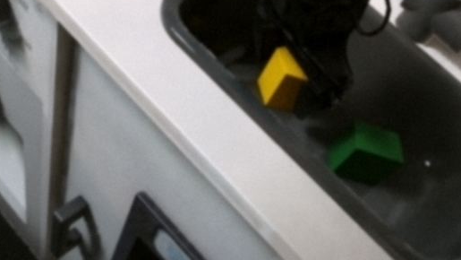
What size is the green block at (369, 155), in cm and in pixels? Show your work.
Real size ≈ 5.2 cm
Edges: (332, 143), (400, 166)
Size in the image = sqrt((400 - 332)^2 + (166 - 143)^2) = 72 px
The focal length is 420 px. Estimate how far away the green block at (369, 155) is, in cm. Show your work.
Depth = focal length * real size / size in the image = 420 * 5.2 / 72 = 30.3 cm
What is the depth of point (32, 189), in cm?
46.6
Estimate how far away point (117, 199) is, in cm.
33.0
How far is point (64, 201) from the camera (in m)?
0.415
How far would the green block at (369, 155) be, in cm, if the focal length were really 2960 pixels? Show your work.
Depth = focal length * real size / size in the image = 2960 * 5.2 / 72 = 213.8 cm
